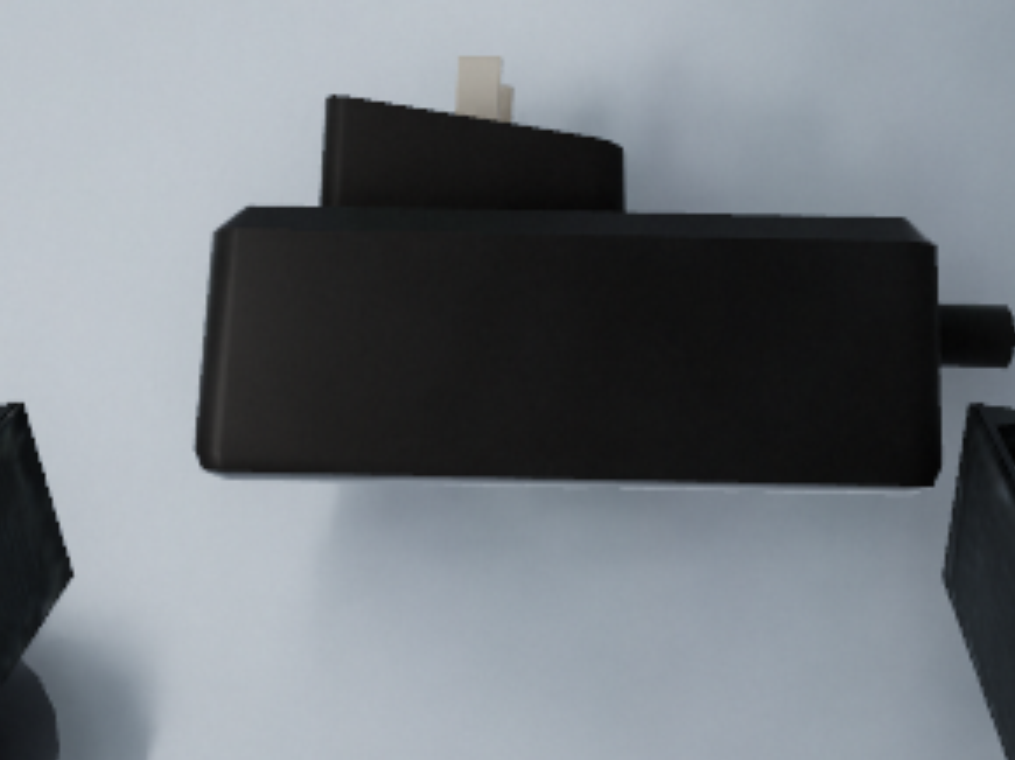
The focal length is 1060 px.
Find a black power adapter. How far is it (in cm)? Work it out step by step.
Location: (778, 355)
Opposite edges: (210, 265), (937, 281)
Size in the image = √((937 - 210)² + (281 - 265)²) = 727 px
True size ≈ 8.5 cm
Depth = focal length · true size / size in the image = 1060 · 8.5 / 727 = 12.4 cm
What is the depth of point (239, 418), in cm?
12.0
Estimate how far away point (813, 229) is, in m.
0.124
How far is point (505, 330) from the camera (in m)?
0.121
